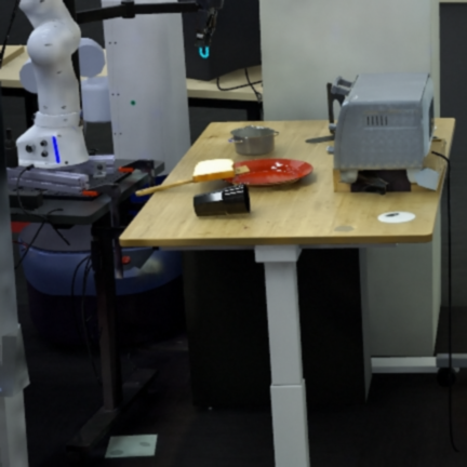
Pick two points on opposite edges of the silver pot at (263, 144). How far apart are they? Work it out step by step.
Physical span ≈ 12.7 cm
Edge pixels: (229, 141), (274, 141)
Apparent span = 274 - 229 = 45 px
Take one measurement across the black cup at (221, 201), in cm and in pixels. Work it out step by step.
Physical span ≈ 14.3 cm
Edge pixels: (193, 205), (249, 198)
Apparent span = √((249 - 193)² + (205 - 198)²) = 56 px
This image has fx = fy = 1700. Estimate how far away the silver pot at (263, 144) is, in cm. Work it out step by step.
Depth = focal length × physical span / apparent span = 1700 × 12.7 / 45 = 479.8 cm
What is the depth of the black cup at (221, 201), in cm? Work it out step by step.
Depth = focal length × physical span / apparent span = 1700 × 14.3 / 56 = 434.1 cm
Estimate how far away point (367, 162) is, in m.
4.301
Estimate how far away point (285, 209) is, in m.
4.247
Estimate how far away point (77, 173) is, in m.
4.811
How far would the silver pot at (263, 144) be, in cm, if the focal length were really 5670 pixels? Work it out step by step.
Depth = focal length × physical span / apparent span = 5670 × 12.7 / 45 = 1600.2 cm
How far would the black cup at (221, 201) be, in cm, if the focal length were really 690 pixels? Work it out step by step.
Depth = focal length × physical span / apparent span = 690 × 14.3 / 56 = 176.2 cm
